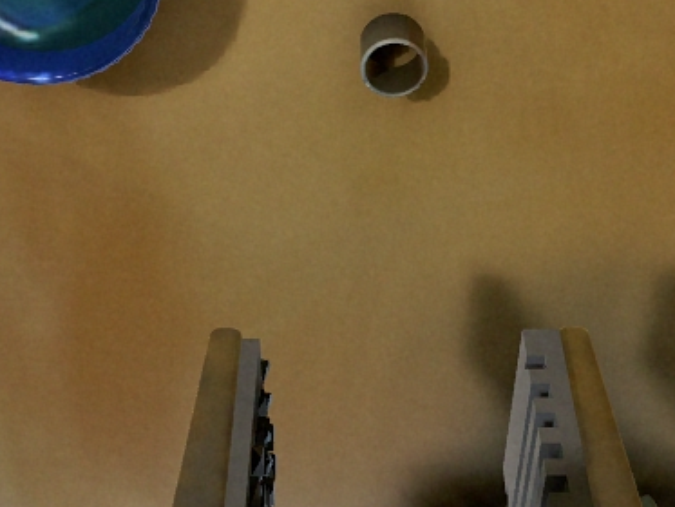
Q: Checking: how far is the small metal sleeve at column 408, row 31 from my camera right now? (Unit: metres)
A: 0.180
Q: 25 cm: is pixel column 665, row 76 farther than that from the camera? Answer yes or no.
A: no
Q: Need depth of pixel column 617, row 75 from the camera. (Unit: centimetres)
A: 19.2
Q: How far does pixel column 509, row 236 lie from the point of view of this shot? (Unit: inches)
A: 8.5
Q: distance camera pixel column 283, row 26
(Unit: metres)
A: 0.186
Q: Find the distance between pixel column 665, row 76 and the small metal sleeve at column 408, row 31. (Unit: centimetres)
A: 4.6
